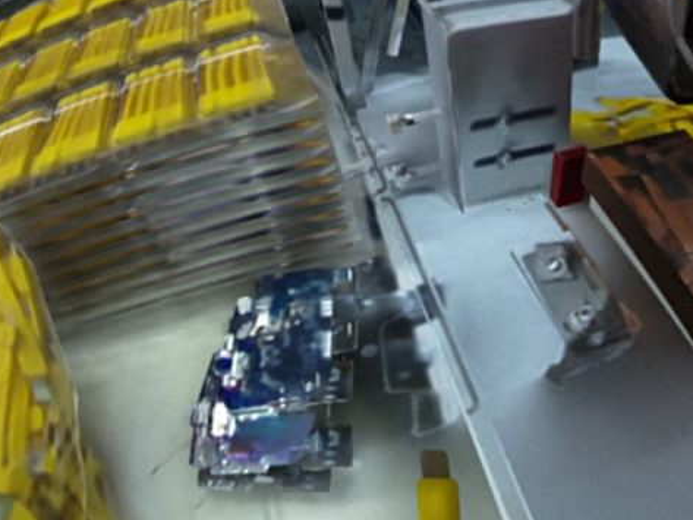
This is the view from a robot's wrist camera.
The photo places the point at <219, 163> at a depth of 0.218 m.
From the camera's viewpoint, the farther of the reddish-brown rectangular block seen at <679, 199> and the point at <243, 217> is the point at <243, 217>.
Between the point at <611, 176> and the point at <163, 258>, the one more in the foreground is the point at <611, 176>.
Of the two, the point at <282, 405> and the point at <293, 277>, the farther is the point at <293, 277>.
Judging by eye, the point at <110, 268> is 0.241 m from the camera.
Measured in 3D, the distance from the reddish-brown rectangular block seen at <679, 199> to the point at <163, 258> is 0.206 m.
